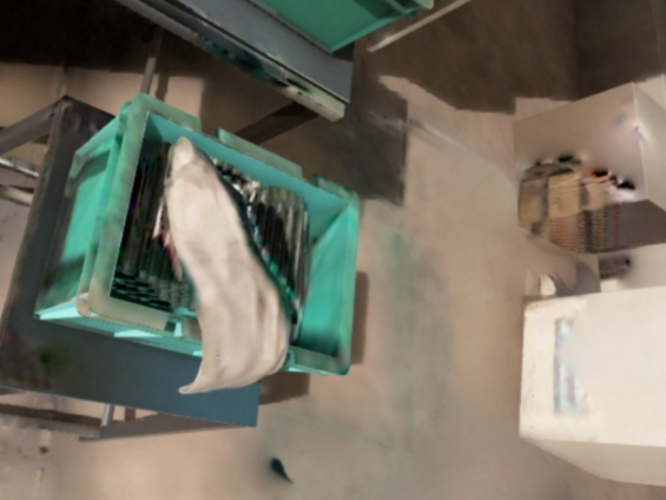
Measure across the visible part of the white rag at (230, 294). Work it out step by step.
Physical span ≈ 20.2 cm
Endpoints: (221, 174), (237, 387)
Span in pixels = √((237 − 221)² + (387 − 174)²) = 214 px
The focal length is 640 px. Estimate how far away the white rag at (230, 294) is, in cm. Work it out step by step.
Distance = focal length × physical span / span in pixels = 640 × 20.2 / 214 = 60.4 cm
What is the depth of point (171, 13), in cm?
66.1
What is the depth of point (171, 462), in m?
1.28
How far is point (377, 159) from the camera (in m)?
1.90
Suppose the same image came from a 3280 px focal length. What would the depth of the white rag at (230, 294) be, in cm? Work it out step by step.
Distance = focal length × physical span / span in pixels = 3280 × 20.2 / 214 = 309.6 cm
